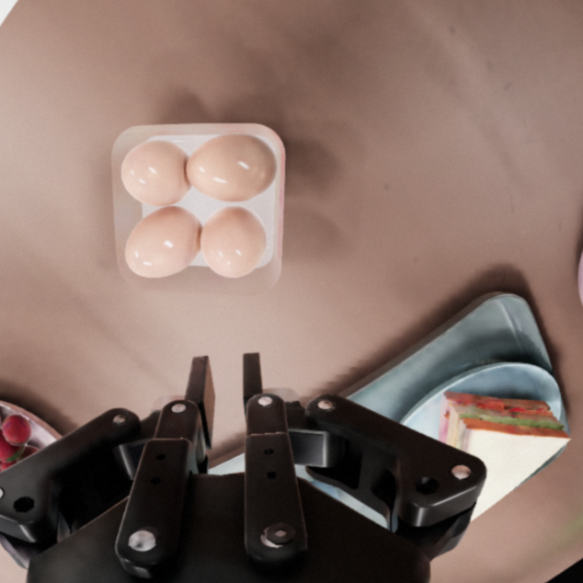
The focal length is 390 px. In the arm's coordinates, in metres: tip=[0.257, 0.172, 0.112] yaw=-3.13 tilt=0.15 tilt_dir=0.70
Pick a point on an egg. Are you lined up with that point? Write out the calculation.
Egg: at (244, 154)
Where the gripper would land: (249, 285)
Gap right in the image ≈ 0.007 m
Gap up in the image ≈ 0.091 m
Image right, in the arm's axes = (cos(yaw), sin(yaw)) = (cos(-3.13), sin(-3.13)) = (-1.000, -0.012)
Image up, in the arm's axes = (-sin(yaw), cos(yaw)) = (0.012, -1.000)
Move = gap right · image right + gap up · image up = 0.007 · (-1.000, -0.012) + 0.091 · (0.012, -1.000) = (-0.006, -0.091) m
Goal = tip + move = (0.257, 0.172) + (-0.006, -0.091) = (0.251, 0.081) m
Distance to move = √((-0.006)² + (-0.091)²) = 0.091 m
Lined up (within 0.02 m)? 0.091 ≥ 0.02, so no
